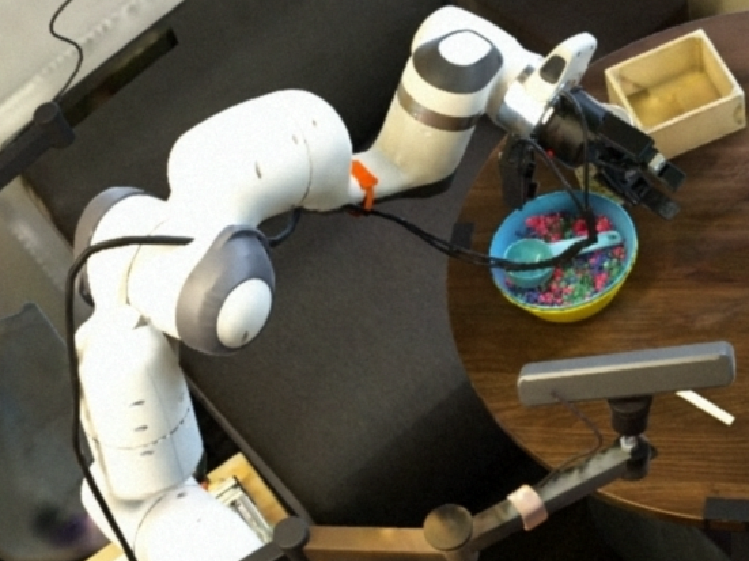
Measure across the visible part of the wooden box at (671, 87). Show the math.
Physical span ~ 14.4 cm
Endpoints: (655, 47), (697, 146)
Span in the image = sqrt((697 - 655)**2 + (146 - 47)**2) = 108 px
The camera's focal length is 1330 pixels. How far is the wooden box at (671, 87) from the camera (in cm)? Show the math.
Depth = focal length * physical span / span in the image = 1330 * 14.4 / 108 = 177.3 cm
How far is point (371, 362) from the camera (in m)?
2.48
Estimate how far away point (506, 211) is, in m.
1.74
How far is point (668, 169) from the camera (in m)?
1.39
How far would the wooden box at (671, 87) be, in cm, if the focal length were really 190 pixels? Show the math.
Depth = focal length * physical span / span in the image = 190 * 14.4 / 108 = 25.3 cm
